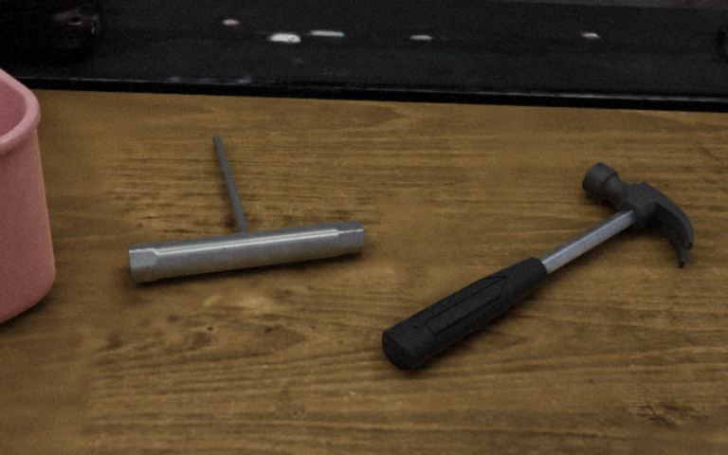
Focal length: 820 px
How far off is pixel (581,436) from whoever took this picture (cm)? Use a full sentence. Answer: Pixel (581,436) has a depth from the camera of 29.9 cm.
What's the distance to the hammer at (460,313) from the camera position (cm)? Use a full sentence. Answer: The hammer at (460,313) lies at roughly 32.4 cm from the camera.
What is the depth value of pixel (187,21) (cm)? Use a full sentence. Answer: Pixel (187,21) lies at roughly 52.9 cm from the camera.
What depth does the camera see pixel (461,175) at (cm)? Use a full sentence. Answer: Seen from the camera, pixel (461,175) lies at a depth of 42.1 cm.
